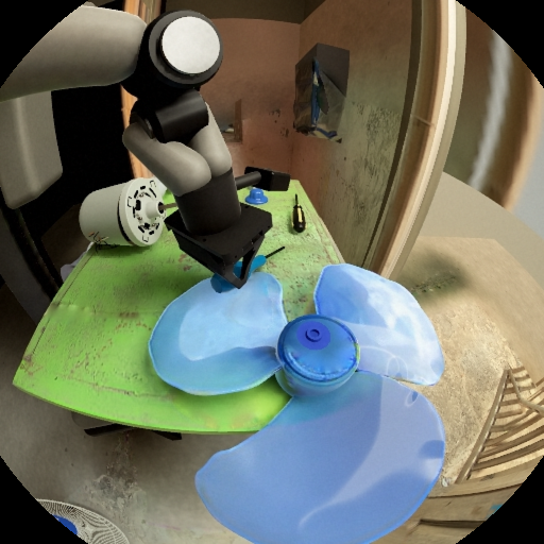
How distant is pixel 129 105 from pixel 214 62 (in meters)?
0.924

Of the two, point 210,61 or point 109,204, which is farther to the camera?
point 109,204

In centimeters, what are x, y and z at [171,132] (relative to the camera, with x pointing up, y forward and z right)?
(10.4, 13.4, -7.5)

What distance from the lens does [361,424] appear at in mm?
142

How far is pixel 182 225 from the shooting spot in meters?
0.208

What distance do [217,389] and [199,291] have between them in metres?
0.143

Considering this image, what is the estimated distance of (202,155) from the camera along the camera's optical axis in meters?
0.158

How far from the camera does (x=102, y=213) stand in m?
0.287

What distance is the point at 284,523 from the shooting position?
85 mm

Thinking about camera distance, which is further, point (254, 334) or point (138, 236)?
point (138, 236)

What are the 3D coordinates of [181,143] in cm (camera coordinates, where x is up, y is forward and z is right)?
(10.1, 14.8, -7.1)

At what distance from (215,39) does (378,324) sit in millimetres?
309

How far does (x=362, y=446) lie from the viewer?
0.127 metres

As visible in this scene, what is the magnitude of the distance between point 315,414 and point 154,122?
25.9 cm

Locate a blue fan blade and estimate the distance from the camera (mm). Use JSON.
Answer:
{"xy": [330, 468], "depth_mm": 119}

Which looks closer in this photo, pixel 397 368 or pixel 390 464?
pixel 390 464

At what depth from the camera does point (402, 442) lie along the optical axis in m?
0.121

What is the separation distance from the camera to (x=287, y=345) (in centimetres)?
18.8
